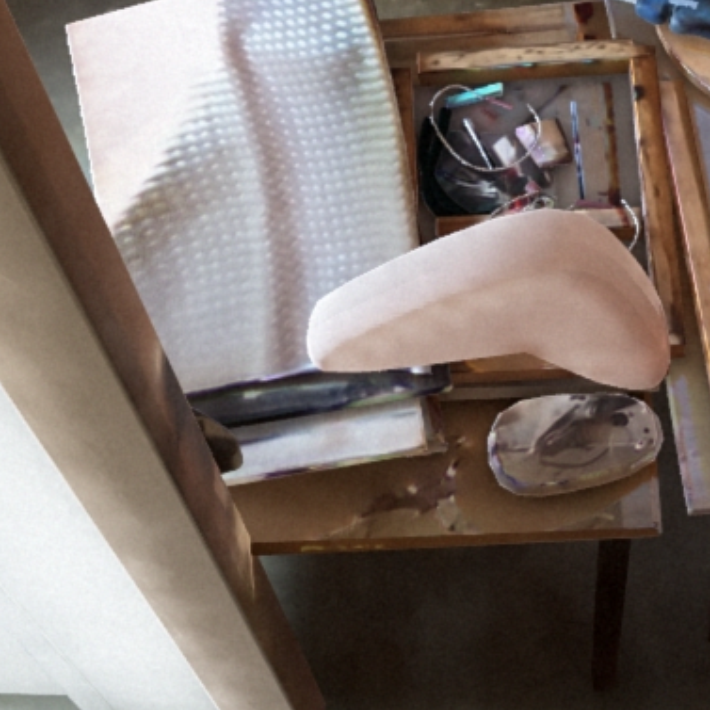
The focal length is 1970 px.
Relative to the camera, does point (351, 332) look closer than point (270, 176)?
Yes

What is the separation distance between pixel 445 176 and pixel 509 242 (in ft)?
2.568

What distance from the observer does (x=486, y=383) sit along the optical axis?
2.111 m

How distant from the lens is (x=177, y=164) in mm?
2162

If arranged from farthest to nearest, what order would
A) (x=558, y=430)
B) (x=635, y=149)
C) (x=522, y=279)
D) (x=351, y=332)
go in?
1. (x=635, y=149)
2. (x=558, y=430)
3. (x=351, y=332)
4. (x=522, y=279)

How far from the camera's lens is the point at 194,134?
2.175m

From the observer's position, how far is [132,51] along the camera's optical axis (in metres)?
2.232

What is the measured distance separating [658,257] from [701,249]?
1.94 inches

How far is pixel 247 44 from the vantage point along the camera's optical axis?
7.306ft

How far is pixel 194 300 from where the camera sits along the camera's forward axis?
82.65 inches

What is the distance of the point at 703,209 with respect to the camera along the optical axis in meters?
2.141

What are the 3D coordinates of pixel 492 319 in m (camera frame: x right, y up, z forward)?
(0.103, 0.027, 1.476)

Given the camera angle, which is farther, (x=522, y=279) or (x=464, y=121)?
(x=464, y=121)

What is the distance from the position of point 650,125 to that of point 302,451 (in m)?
0.538

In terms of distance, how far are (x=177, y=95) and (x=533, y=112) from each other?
15.69 inches

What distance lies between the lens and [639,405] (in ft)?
6.808

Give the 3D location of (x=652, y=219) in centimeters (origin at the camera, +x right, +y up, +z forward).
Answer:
(32.5, 14.8, 213.5)
